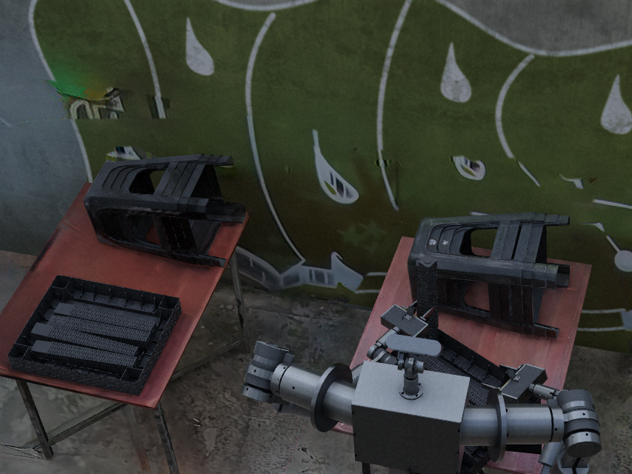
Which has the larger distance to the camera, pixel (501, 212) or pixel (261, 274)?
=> pixel (261, 274)
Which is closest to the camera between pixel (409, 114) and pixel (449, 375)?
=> pixel (449, 375)
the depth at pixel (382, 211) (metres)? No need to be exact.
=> roughly 5.1 meters
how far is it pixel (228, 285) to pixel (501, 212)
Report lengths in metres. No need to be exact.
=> roughly 1.5 meters
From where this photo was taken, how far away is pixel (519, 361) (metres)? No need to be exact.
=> roughly 4.4 meters
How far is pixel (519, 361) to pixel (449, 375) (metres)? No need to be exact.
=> roughly 1.1 meters
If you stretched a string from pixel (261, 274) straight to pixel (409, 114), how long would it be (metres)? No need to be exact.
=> roughly 1.4 meters
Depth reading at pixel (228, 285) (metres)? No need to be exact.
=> roughly 5.8 meters
